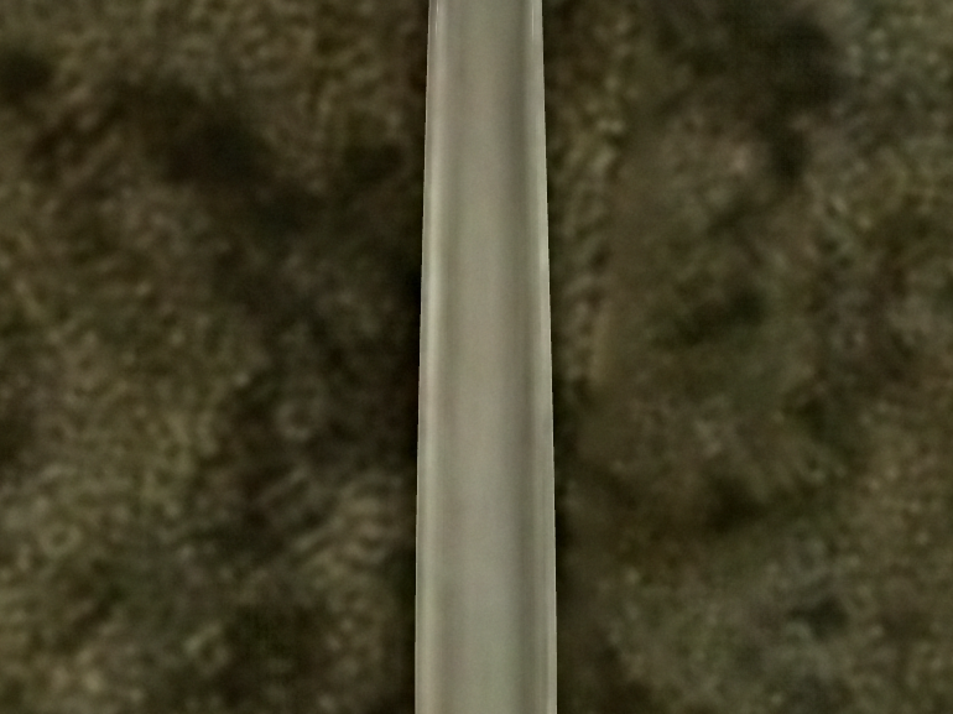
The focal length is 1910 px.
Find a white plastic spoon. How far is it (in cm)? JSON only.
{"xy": [498, 578], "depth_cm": 15.0}
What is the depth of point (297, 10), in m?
0.15
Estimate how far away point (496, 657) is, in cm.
14.9
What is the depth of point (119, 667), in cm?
15.1
